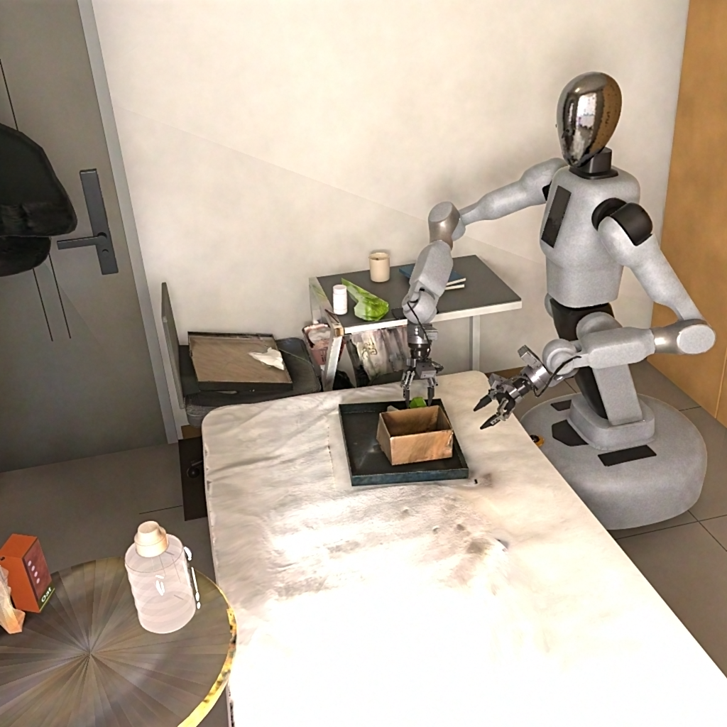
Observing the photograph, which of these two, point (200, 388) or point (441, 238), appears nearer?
point (441, 238)

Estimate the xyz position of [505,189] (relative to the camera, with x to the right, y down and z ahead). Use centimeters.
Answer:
(43.5, -53.5, 254.1)

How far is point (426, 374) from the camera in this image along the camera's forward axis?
2387mm

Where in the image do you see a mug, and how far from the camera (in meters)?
(378, 260), 3.081 meters

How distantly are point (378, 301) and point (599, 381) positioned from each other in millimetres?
771

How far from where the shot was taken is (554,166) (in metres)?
2.472

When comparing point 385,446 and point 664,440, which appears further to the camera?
point 664,440

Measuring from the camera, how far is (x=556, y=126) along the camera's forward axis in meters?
2.244

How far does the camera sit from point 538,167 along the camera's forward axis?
2.496 m

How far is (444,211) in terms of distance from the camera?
2572 millimetres

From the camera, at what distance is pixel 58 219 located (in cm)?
270.4

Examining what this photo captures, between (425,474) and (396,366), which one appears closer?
(425,474)

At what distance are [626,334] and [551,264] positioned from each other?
0.329 meters

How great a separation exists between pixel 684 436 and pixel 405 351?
1032mm

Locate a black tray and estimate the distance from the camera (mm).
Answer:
(365,463), 2414 mm

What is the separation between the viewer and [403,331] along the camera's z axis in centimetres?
311.6

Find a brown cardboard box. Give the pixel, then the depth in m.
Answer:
[410, 433], 2.544 m

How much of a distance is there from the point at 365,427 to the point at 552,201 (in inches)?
34.60

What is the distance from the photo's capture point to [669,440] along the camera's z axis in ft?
8.749

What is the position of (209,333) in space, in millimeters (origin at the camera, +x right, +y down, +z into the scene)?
(-583, -114, 3125)

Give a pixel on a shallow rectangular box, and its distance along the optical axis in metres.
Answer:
[221,373], 2.889 metres
